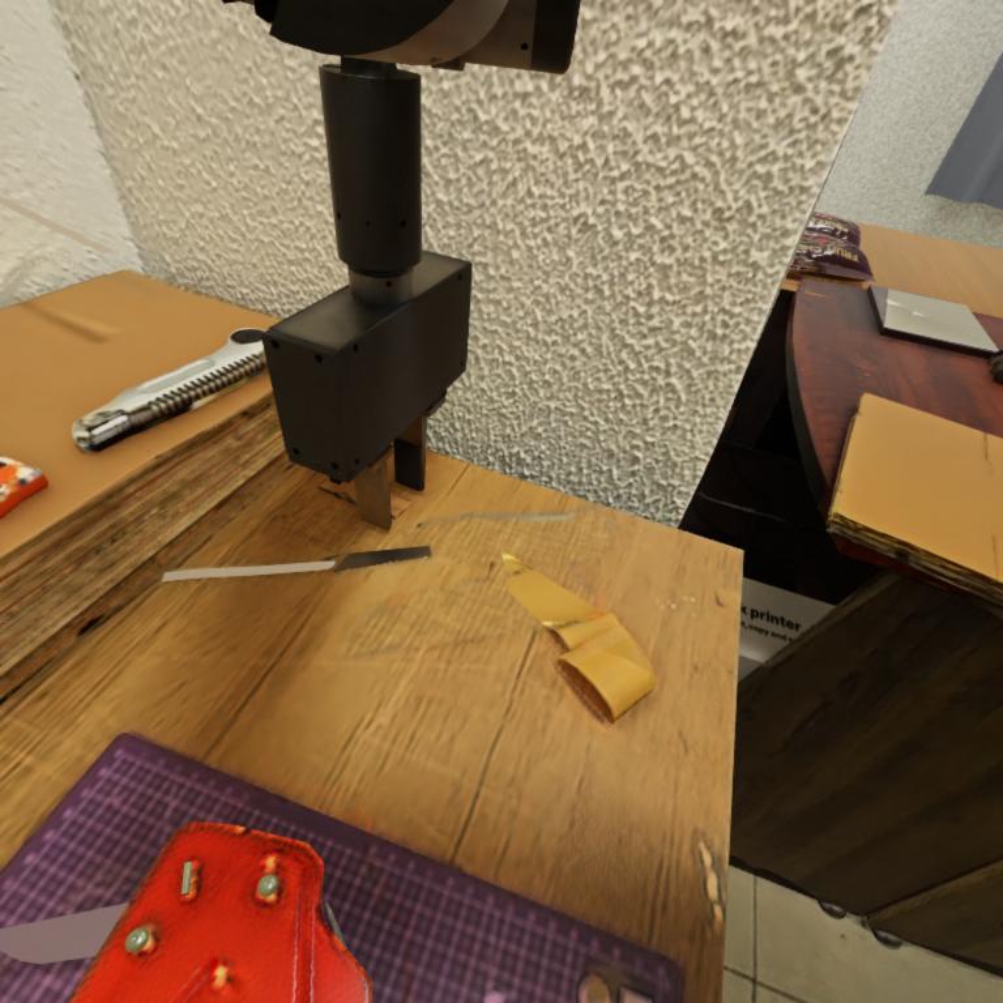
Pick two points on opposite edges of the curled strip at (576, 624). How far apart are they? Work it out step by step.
Actual size ≈ 11.8 cm
Opposite edges: (533, 569), (638, 702)
Size in the image = sqrt((638 - 533)^2 + (702 - 569)^2) = 169 px
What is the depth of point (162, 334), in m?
0.433
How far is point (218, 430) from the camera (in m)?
0.363
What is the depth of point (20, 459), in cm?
31.5
